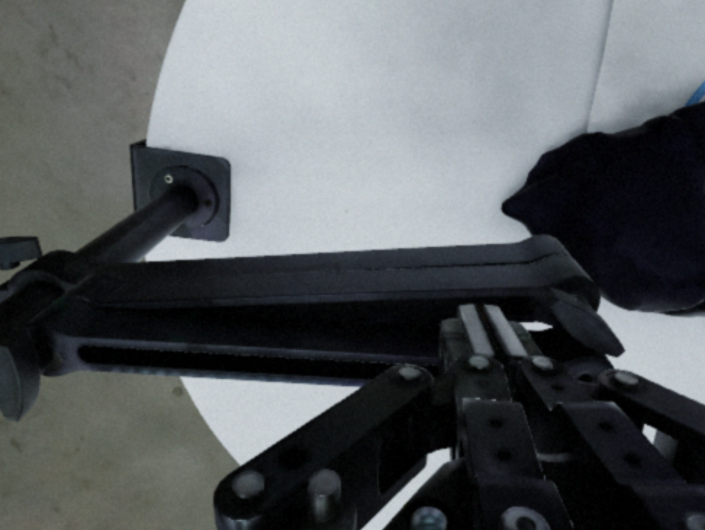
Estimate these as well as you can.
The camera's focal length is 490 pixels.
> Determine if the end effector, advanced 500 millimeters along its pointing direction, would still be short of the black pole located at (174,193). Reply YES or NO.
NO
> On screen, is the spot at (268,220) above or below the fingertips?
above
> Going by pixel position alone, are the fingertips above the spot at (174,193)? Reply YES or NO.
NO
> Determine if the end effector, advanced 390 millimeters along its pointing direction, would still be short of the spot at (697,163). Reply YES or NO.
NO
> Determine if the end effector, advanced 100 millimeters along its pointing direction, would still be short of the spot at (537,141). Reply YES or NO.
YES
